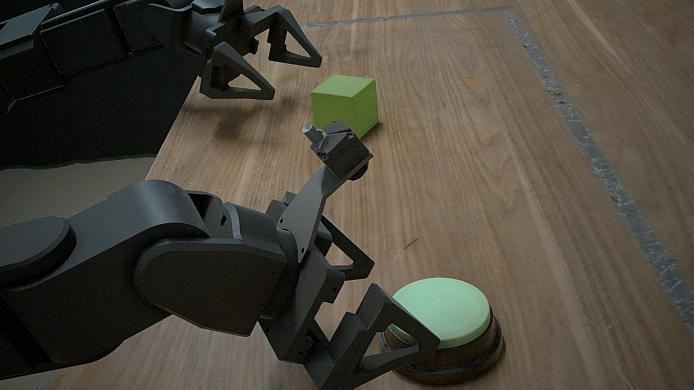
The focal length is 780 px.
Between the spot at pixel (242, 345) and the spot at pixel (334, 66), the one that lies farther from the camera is the spot at pixel (334, 66).
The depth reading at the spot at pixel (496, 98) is 93.8 cm.
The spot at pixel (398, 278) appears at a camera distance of 64.2 cm.
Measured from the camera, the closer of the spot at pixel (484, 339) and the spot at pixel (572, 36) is the spot at pixel (484, 339).
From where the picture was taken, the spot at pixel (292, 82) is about 104.9 cm away.
